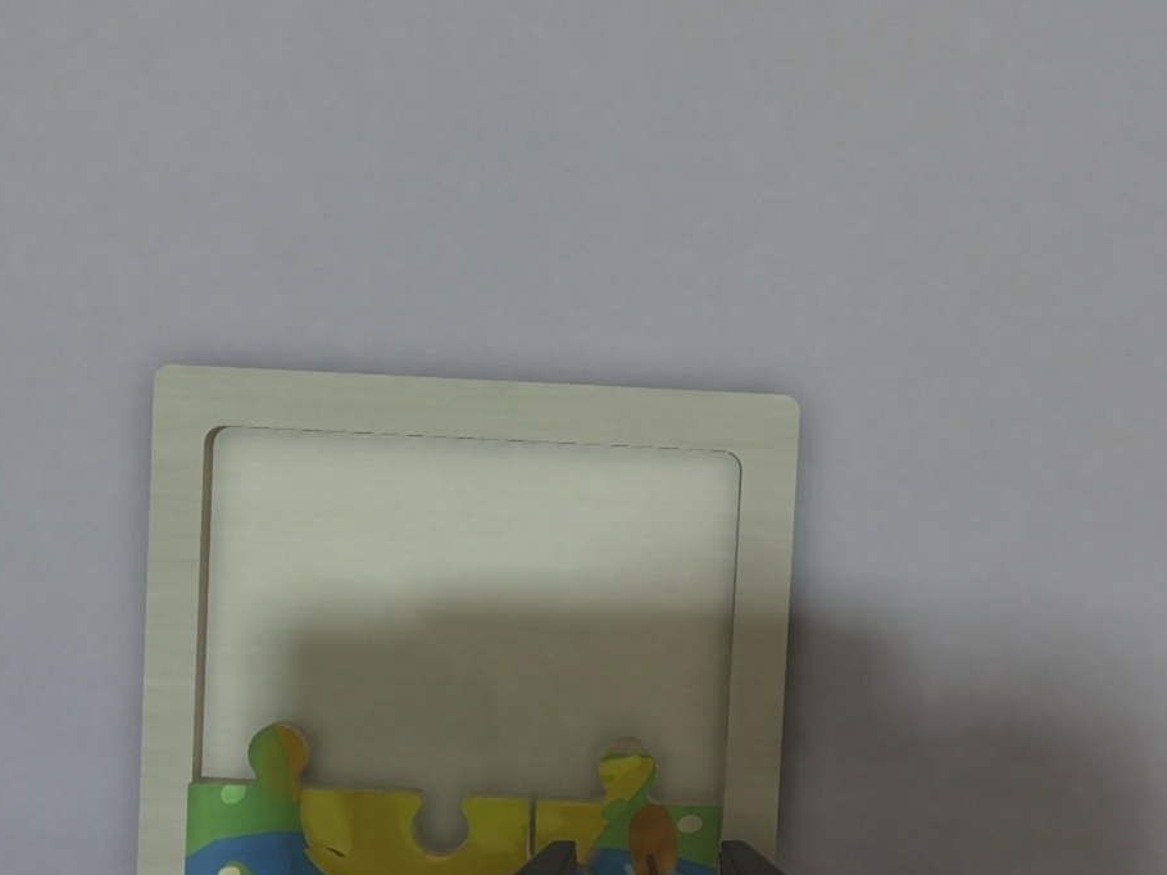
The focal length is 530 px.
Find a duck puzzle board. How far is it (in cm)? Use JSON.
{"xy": [643, 586], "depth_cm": 9.0}
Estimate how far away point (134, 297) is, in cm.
9.2
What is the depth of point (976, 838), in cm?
9.4
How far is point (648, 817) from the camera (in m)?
0.09
